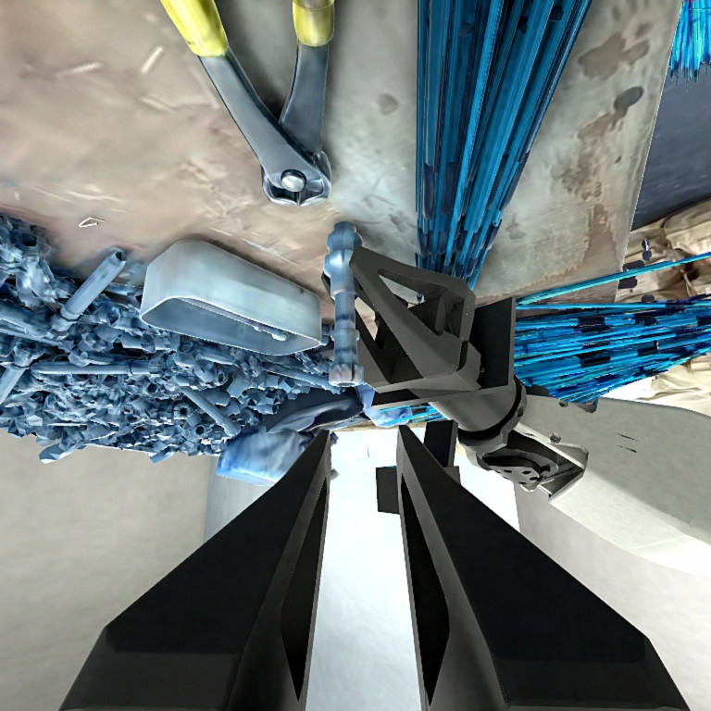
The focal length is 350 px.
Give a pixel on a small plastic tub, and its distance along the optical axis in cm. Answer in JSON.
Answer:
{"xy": [222, 280], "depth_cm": 20.5}

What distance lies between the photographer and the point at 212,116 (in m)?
0.132

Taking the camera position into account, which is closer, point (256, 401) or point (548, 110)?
point (548, 110)

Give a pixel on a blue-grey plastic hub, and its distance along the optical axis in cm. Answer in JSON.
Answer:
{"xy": [334, 263], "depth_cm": 18.2}

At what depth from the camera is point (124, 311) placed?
0.803 feet

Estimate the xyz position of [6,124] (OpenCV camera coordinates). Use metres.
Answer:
(-0.134, -0.088, 0.133)

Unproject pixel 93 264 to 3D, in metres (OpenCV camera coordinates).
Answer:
(-0.173, -0.060, 0.229)

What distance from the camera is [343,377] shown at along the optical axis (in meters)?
0.165

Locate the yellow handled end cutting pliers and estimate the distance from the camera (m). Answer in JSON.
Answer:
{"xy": [291, 157], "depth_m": 0.134}

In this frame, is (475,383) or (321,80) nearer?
(321,80)

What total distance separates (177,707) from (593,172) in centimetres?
21.9

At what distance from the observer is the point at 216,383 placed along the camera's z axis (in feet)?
1.079

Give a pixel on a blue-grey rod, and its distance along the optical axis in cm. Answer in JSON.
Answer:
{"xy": [344, 340], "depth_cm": 17.4}

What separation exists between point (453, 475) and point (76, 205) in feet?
0.781

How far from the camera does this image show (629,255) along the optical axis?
1476 millimetres

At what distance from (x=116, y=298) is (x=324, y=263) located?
0.629 ft

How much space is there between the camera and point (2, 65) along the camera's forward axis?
11.3cm

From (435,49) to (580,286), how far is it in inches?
8.88

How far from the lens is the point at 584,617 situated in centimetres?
4.2

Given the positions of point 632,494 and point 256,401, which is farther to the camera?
point 256,401

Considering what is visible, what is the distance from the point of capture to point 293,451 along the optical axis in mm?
493
